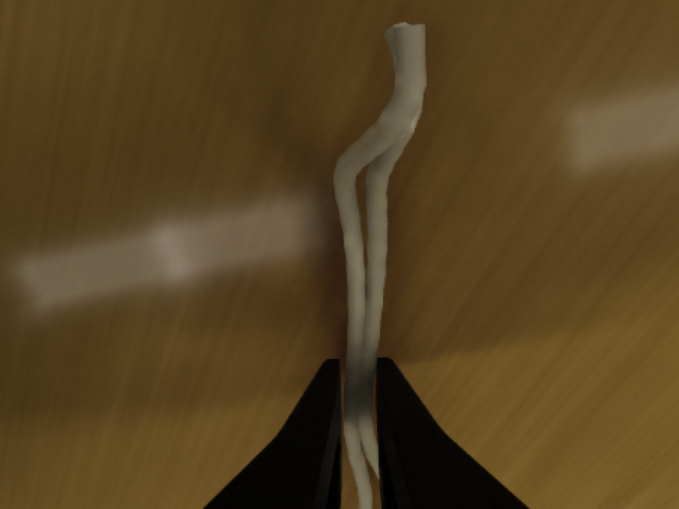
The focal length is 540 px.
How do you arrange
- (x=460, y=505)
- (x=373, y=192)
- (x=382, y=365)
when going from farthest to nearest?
(x=382, y=365)
(x=373, y=192)
(x=460, y=505)

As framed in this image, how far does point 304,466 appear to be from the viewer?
7.0 cm

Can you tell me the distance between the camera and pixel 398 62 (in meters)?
0.059

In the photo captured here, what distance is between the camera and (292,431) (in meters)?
0.079

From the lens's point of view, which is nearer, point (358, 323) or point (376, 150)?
point (376, 150)

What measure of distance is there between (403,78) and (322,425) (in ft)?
0.167

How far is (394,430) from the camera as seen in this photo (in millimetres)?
79

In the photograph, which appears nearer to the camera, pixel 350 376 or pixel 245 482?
pixel 245 482

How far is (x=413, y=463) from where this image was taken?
0.228 ft

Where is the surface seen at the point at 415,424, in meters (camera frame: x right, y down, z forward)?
(0.011, 0.025, 0.080)

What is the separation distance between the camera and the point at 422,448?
0.241 ft

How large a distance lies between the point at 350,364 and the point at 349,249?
26 mm

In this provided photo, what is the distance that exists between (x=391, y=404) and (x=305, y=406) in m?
0.014

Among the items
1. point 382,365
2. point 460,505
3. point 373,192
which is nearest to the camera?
point 460,505

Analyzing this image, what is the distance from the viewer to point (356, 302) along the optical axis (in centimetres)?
10.0

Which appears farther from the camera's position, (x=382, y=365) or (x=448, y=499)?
(x=382, y=365)

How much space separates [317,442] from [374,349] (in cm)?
3.3

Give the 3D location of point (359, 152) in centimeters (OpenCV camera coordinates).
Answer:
(0.3, -1.3, 6.9)

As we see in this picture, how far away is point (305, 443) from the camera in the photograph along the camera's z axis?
7.6 cm

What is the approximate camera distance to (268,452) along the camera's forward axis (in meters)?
0.074

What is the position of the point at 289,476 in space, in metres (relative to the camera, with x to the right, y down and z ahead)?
(-0.006, 0.028, 0.068)
